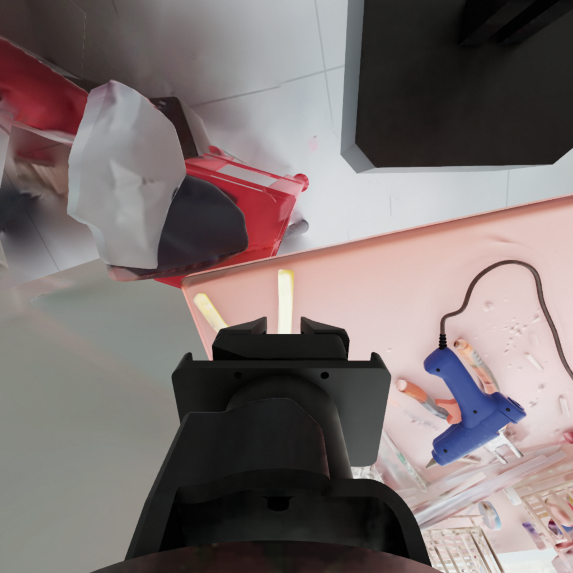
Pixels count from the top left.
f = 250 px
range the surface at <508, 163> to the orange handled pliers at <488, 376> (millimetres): 714
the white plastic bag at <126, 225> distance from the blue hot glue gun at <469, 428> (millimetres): 509
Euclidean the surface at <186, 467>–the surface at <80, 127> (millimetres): 507
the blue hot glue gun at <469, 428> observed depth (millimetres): 276
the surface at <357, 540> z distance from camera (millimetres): 78
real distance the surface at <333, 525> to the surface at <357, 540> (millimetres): 11
